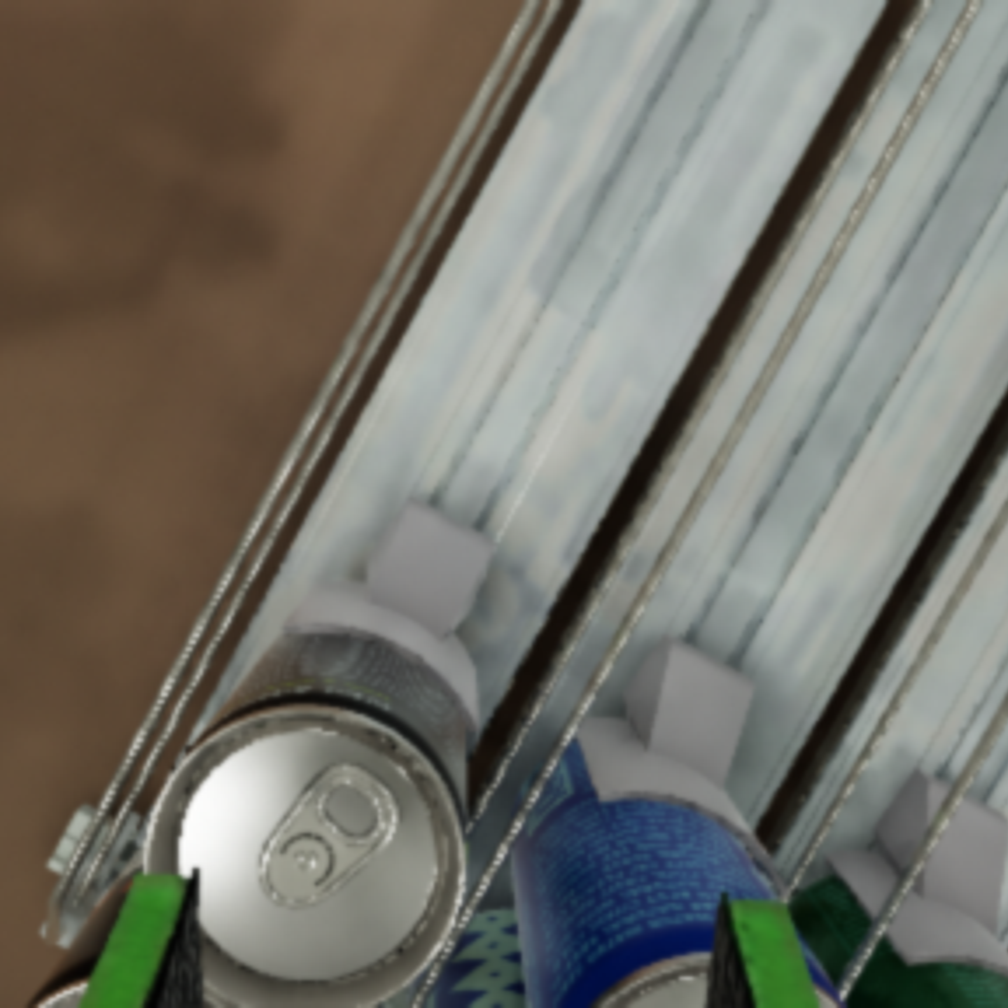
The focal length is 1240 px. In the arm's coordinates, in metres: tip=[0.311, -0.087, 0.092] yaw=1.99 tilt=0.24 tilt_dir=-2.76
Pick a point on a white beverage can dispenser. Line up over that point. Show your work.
White beverage can dispenser: pixel (901, 271)
Going straight down, the gripper lands at: (456, 827)
Gap right in the image ≈ 0.107 m
Gap up in the image ≈ 0.105 m
Image right, in the arm's axes = (cos(yaw), sin(yaw)) = (cos(1.99), sin(1.99)) = (-0.407, 0.913)
Image up, in the arm's axes = (-sin(yaw), cos(yaw)) = (-0.913, -0.407)
Move = gap right × image right + gap up × image up = 0.107 × (-0.407, 0.913) + 0.105 × (-0.913, -0.407) = (-0.139, 0.055) m
Target = tip + move = (0.311, -0.087) + (-0.139, 0.055) = (0.172, -0.032) m
Distance to move = √((-0.139)² + 0.055²) = 0.149 m
Lined up before the move (within 0.02 m)? 0.149 ≥ 0.02, so no
